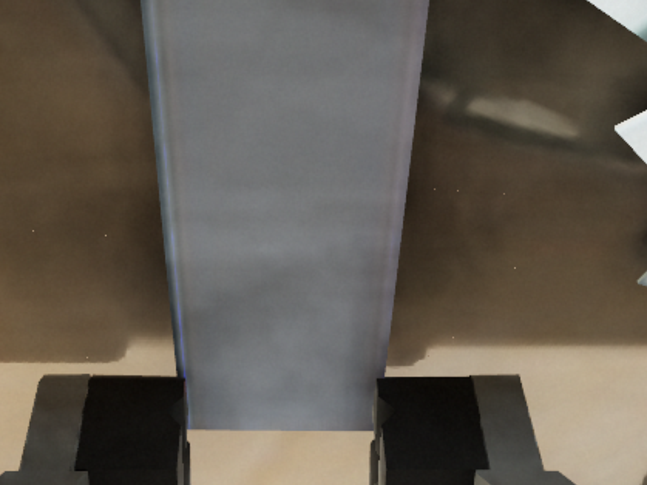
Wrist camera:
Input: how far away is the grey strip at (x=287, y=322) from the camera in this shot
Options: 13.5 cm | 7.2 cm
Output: 13.5 cm
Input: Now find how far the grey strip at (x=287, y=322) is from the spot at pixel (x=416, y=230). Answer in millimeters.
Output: 18 mm
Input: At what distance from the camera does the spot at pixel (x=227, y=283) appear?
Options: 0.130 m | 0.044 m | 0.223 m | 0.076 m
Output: 0.130 m
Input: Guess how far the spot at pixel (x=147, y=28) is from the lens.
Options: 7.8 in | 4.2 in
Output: 4.2 in
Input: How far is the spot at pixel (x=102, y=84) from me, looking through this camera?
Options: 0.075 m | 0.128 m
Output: 0.128 m
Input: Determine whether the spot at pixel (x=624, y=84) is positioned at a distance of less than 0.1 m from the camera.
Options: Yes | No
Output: No
